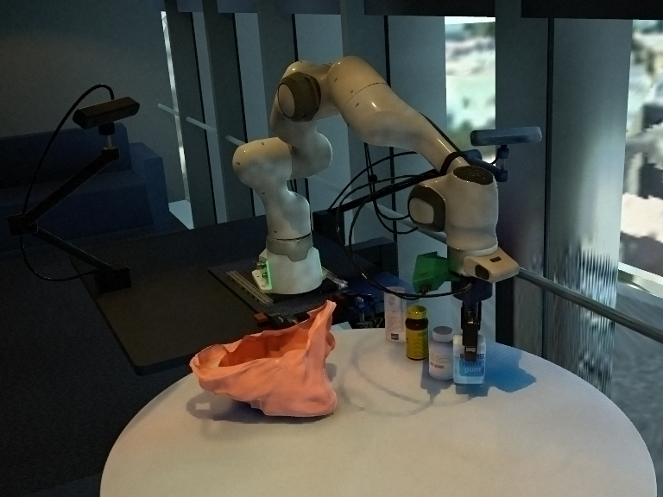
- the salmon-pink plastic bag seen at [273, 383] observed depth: 1.40 m
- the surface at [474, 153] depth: 2.12 m
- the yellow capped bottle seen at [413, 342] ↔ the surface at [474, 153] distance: 0.71 m
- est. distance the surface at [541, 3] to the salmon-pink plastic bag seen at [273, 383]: 1.40 m
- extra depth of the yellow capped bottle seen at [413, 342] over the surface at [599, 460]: 0.34 m
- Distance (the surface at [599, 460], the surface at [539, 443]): 0.10 m
